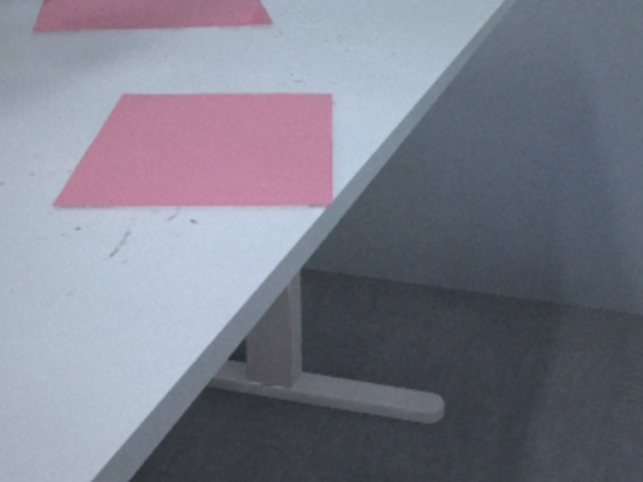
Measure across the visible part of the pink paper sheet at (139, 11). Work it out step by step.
Physical size ≈ 29.9 cm
Edges: (37, 14), (265, 8)
Size in pixels = √((265 − 37)² + (14 − 8)²) = 228 px
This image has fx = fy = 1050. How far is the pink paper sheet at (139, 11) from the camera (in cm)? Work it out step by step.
Distance = focal length × physical size / size in pixels = 1050 × 29.9 / 228 = 137.7 cm
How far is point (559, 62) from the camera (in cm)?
216.2
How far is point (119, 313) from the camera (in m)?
0.641
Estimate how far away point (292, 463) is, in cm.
180.4
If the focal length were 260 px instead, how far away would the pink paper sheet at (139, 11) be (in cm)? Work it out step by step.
Distance = focal length × physical size / size in pixels = 260 × 29.9 / 228 = 34.1 cm
